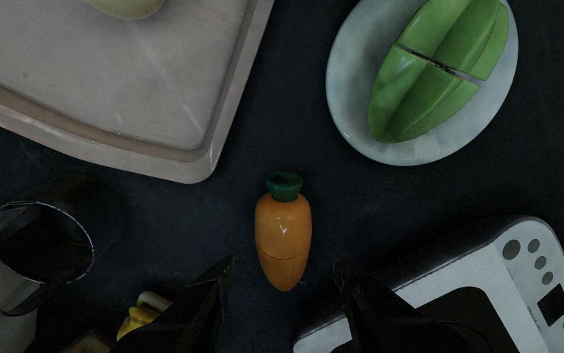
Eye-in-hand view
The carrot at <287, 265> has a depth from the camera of 173 mm.
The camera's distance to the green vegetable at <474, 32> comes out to 117 mm.
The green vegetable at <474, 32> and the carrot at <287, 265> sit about 142 mm from each other.
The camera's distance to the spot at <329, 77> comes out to 157 mm.
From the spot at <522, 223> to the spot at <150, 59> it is 229 mm.
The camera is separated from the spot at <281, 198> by 165 mm.
